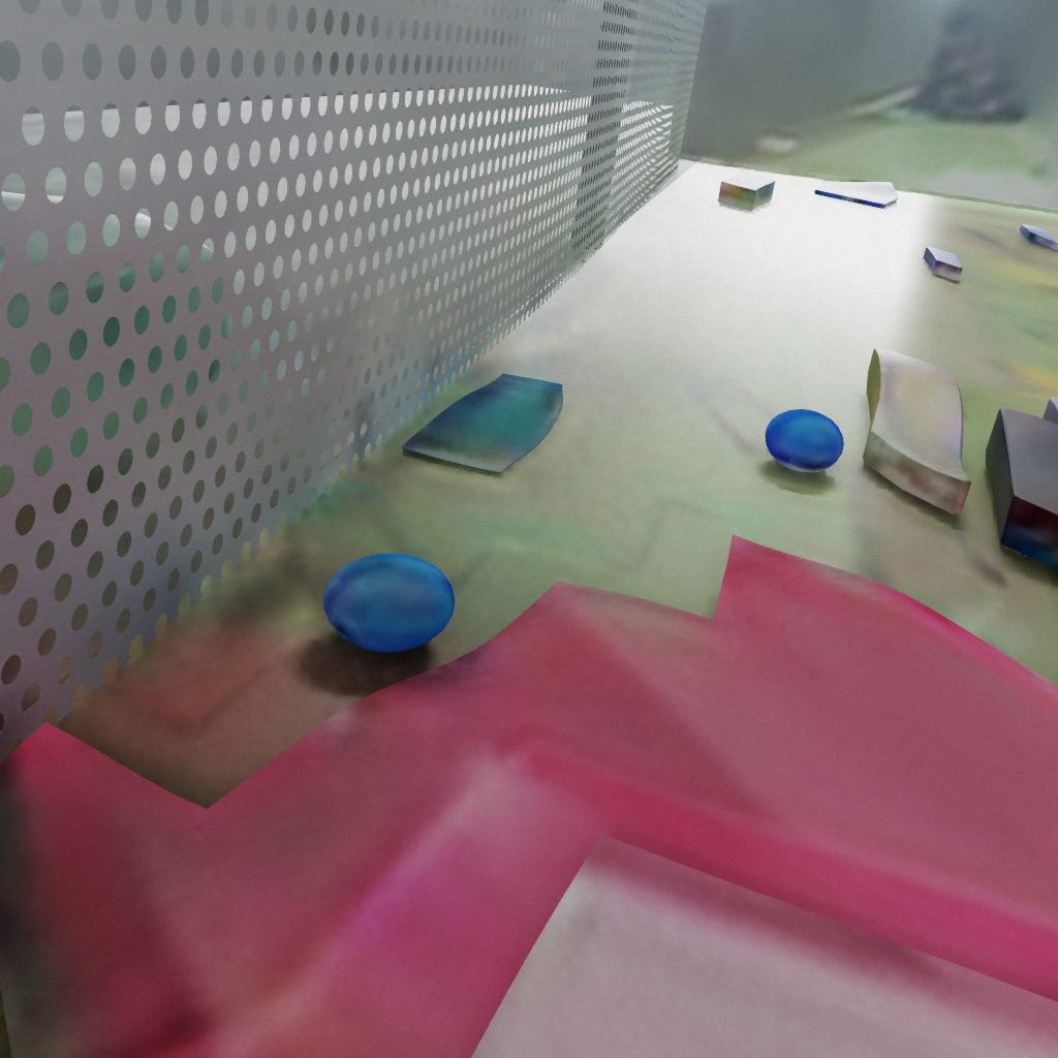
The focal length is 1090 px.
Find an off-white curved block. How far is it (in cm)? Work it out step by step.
Location: (923, 440)
Opposite edges: (869, 428), (962, 433)
Size in the image = √((962 - 869)² + (433 - 428)²) = 93 px
Physical size ≈ 3.8 cm
Depth = focal length × physical size / size in the image = 1090 × 3.8 / 93 = 44.5 cm
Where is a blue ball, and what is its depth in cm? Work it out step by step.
Location: (365, 592)
Opposite edges: (323, 602), (454, 602)
Size in the image = 454 - 323 = 131 px
Physical size ≈ 3.1 cm
Depth = focal length × physical size / size in the image = 1090 × 3.1 / 131 = 25.8 cm
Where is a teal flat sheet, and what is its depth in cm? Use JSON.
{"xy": [498, 417], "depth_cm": 42.3}
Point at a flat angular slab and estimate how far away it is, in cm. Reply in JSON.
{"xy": [830, 189], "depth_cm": 136.0}
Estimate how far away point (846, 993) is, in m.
0.162
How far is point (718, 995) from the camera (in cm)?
15.7
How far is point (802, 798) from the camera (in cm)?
21.9
